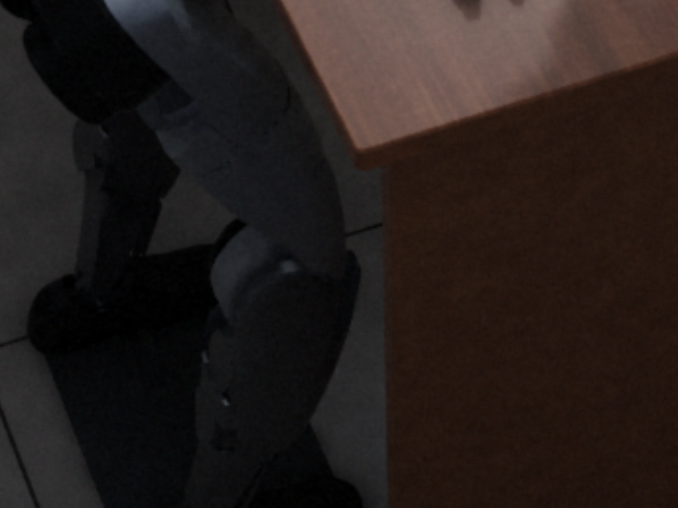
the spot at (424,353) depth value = 2.10 m
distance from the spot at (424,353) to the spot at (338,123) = 0.27 m
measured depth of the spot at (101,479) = 2.60 m
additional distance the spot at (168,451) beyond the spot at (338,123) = 0.72 m
